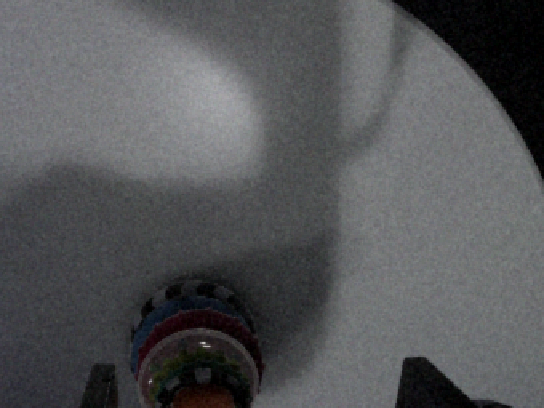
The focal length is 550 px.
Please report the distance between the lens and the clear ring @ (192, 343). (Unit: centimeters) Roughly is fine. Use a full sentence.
The clear ring @ (192, 343) has a depth from the camera of 34 centimeters.
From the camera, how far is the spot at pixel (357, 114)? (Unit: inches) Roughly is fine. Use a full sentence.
From the lens, the spot at pixel (357, 114) is about 18 inches away.
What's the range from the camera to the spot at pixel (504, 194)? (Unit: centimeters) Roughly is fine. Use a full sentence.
Looking through the camera, the spot at pixel (504, 194) is about 49 centimeters away.
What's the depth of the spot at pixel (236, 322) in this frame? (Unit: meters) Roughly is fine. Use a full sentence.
In camera coordinates, the spot at pixel (236, 322) has a depth of 0.38 meters.
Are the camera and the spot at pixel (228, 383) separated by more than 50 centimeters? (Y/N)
N.
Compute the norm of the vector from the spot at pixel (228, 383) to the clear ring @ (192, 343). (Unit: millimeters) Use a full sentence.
The straight-line distance between the spot at pixel (228, 383) and the clear ring @ (192, 343) is 41 millimeters.
